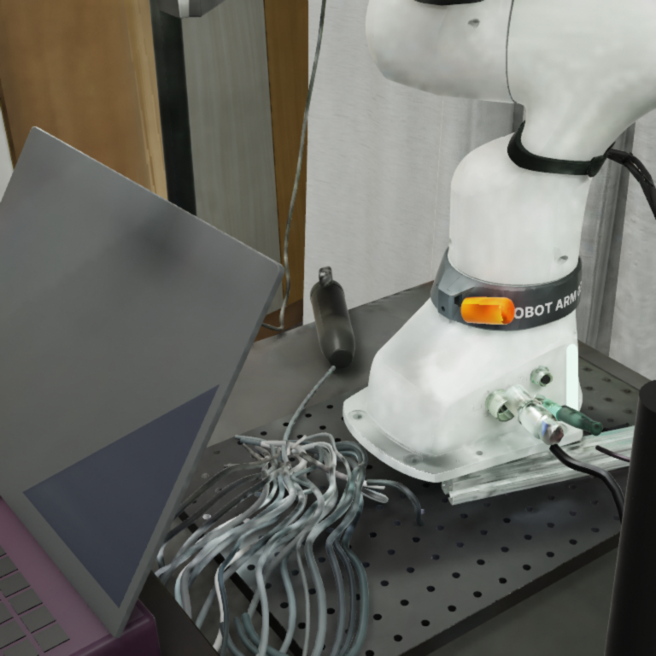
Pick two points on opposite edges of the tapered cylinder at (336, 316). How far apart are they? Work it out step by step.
Physical span ≈ 3.9 cm
Opposite edges: (315, 321), (349, 314)
Span in pixels = √((349 - 315)² + (321 - 314)²) = 35 px
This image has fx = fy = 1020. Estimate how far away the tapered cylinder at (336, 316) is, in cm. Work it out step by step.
Distance from the camera = focal length · physical span / span in pixels = 1020 · 3.9 / 35 = 113.7 cm
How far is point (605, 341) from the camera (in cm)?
145.9
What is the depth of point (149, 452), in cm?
61.1
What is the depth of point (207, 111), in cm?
234.6
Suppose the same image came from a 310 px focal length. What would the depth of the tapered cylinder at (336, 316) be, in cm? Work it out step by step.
Distance from the camera = focal length · physical span / span in pixels = 310 · 3.9 / 35 = 34.5 cm
